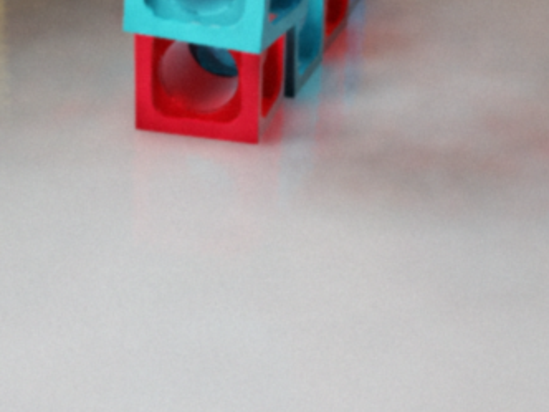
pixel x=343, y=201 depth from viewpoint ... 51.0 centimeters
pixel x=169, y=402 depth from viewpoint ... 39.7 centimeters
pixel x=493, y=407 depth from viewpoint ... 40.2 centimeters
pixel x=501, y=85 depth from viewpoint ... 61.2 centimeters
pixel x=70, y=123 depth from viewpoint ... 55.9 centimeters
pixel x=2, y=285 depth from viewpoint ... 44.8 centimeters
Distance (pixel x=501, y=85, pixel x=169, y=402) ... 26.2 centimeters
